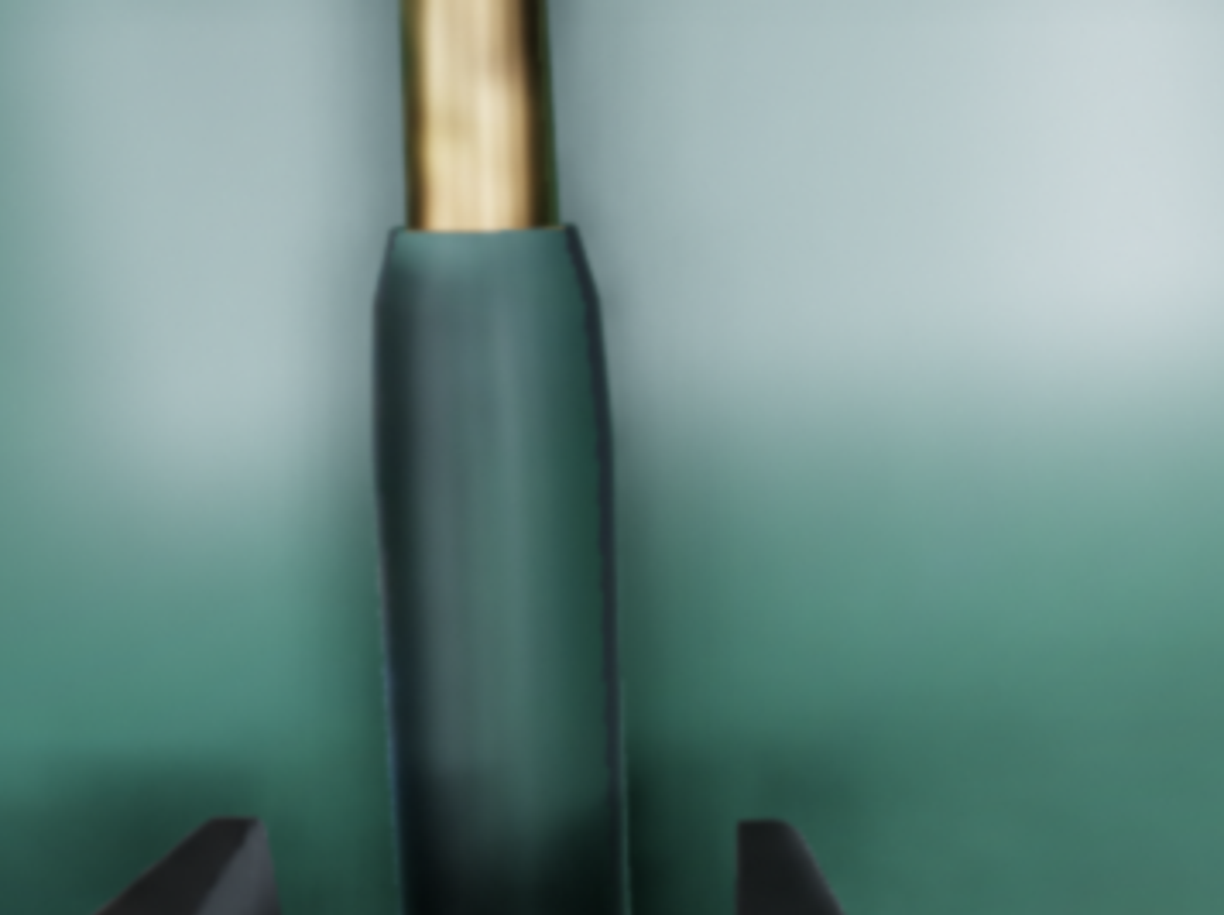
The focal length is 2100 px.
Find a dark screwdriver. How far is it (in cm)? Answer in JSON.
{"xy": [526, 385], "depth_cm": 11.2}
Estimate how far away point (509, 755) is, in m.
0.116
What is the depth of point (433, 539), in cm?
11.4
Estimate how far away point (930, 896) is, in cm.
13.5
